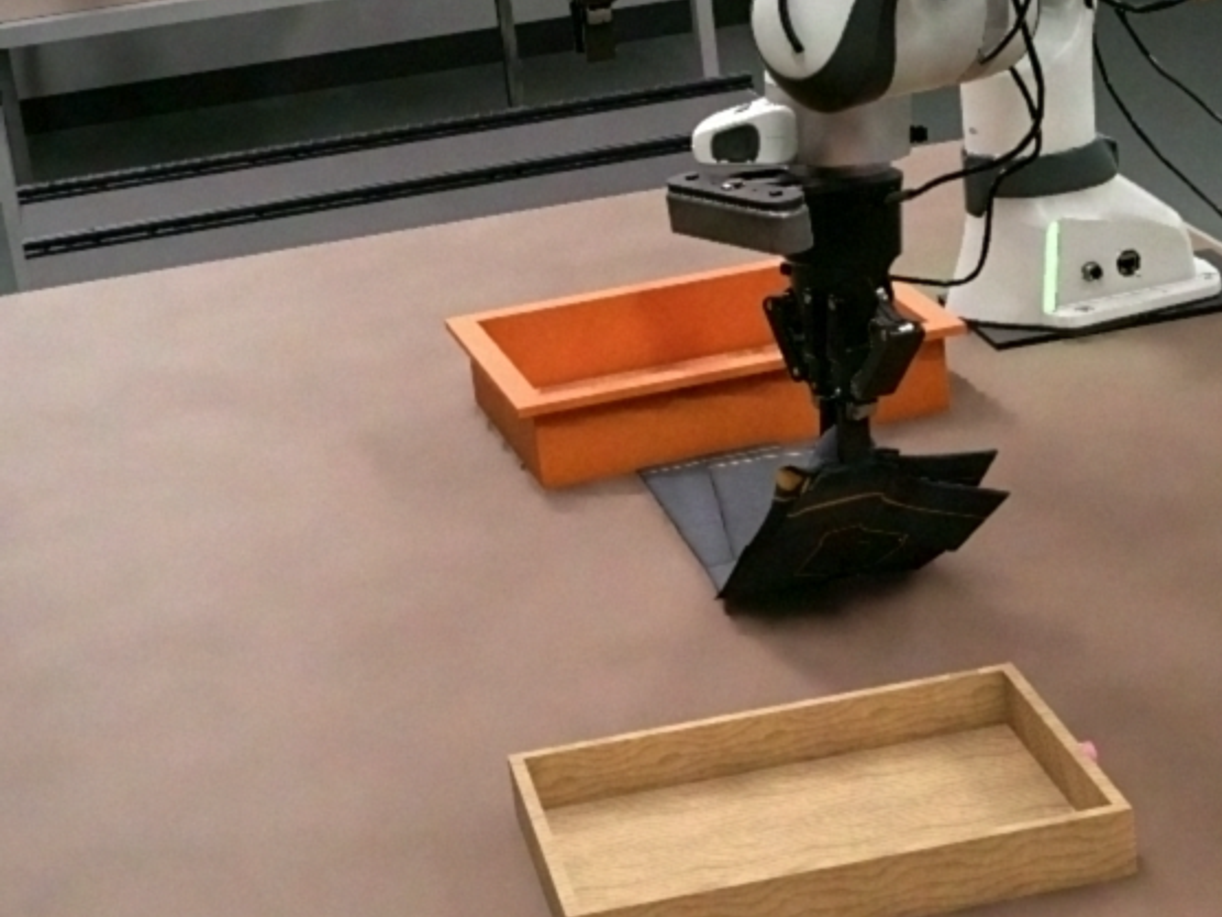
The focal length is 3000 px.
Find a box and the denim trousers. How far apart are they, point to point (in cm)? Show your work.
Box: at (794, 847), depth ~ 165.8 cm
Denim trousers: at (805, 506), depth ~ 187.9 cm
Difference in the image plane ~ 19.1 cm
Depth difference = 187.9 - 165.8 = 22.1 cm
Straight-line distance = sqrt(difference in the image plane**2 + depth difference**2) = sqrt(19.1**2 + 22.1**2) = 29.2 cm
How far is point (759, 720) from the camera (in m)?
1.749
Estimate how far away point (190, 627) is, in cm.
209.9
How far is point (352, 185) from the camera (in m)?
3.631
